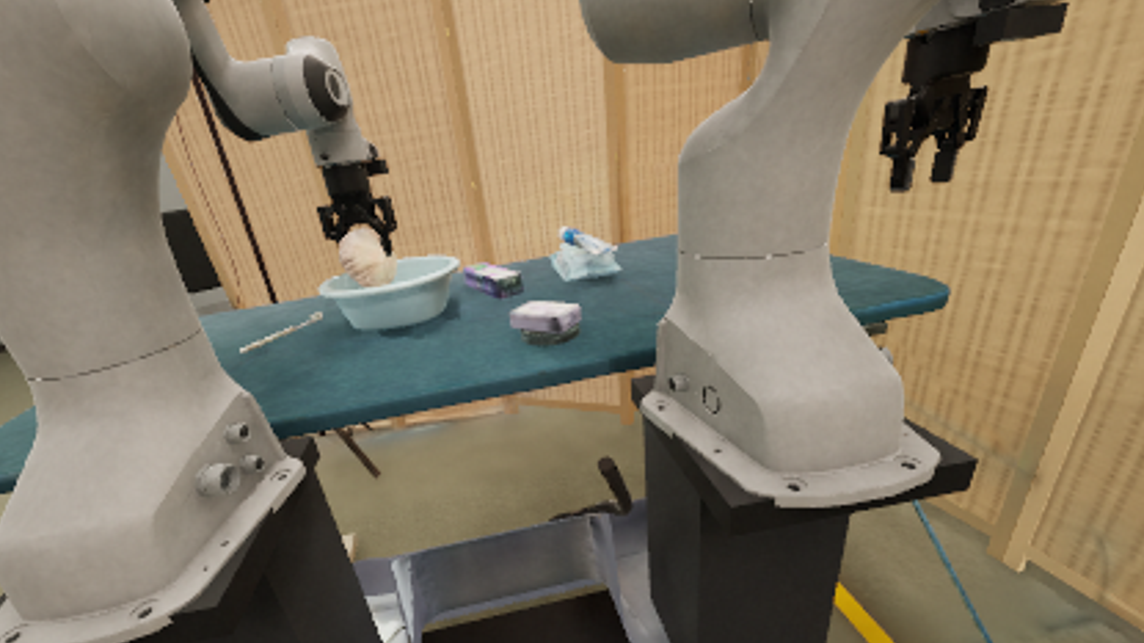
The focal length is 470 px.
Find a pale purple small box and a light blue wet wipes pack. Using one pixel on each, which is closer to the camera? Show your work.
Pale purple small box: pixel (566, 313), depth: about 65.4 cm
Light blue wet wipes pack: pixel (580, 260), depth: about 96.9 cm
Comparison: 65.4 < 96.9
Closer: pale purple small box
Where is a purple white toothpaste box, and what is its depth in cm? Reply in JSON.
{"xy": [497, 277], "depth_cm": 92.2}
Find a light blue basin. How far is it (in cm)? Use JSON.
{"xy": [409, 291], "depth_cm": 80.3}
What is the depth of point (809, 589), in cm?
45.6
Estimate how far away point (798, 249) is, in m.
0.33
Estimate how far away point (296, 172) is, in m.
1.65
